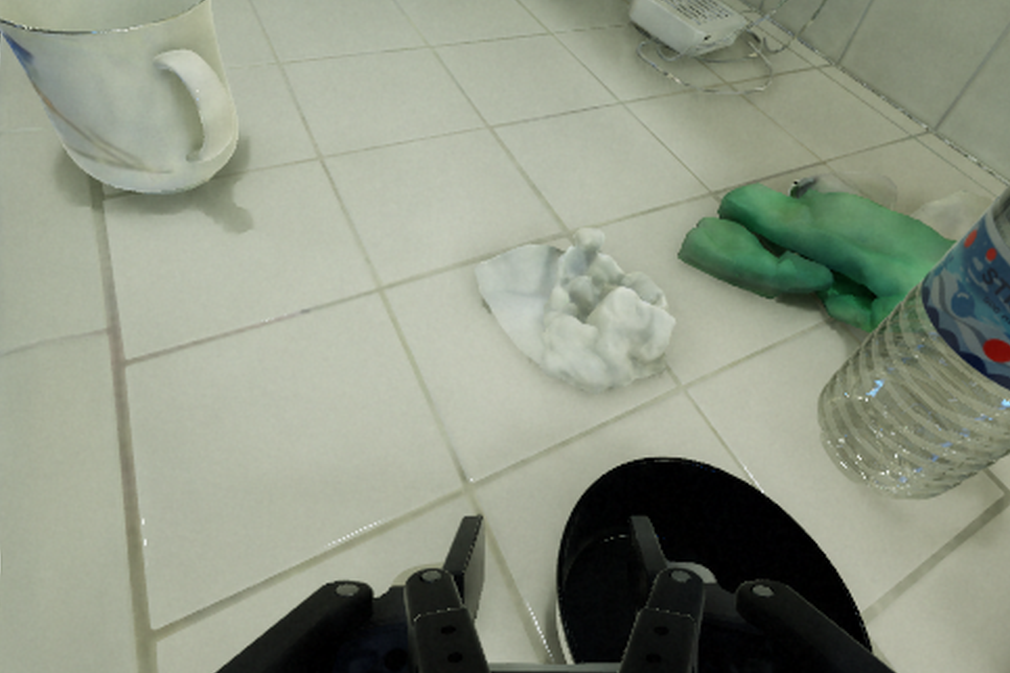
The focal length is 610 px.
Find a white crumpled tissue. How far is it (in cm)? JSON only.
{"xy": [561, 314], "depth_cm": 29.4}
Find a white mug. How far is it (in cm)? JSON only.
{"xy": [118, 103], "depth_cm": 26.8}
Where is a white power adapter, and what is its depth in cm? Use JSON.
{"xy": [678, 26], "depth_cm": 51.0}
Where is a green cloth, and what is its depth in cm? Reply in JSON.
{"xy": [816, 212], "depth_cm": 34.9}
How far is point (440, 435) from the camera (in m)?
0.255
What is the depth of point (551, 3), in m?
0.565
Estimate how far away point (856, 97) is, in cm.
53.2
